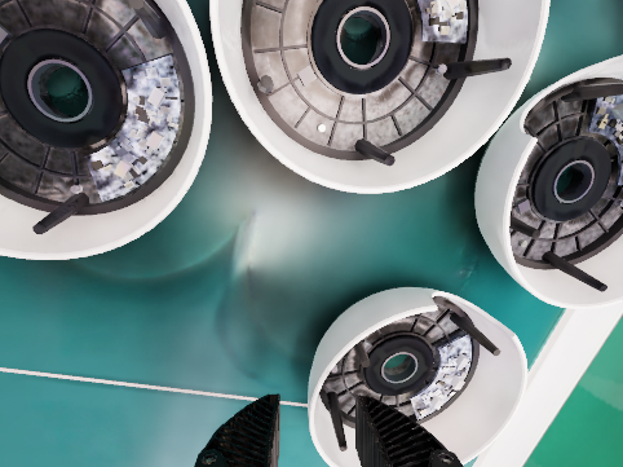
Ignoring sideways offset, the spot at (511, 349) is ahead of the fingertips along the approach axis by 1.5 cm.
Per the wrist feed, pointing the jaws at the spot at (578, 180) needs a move up.
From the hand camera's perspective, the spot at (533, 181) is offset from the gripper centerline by 11.8 cm up.
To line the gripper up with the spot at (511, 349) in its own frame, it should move 10.5 cm right and 2.9 cm up.
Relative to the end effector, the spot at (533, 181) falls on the right.
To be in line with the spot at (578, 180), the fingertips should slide 14.3 cm right.
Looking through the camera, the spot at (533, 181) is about 17.2 cm away.
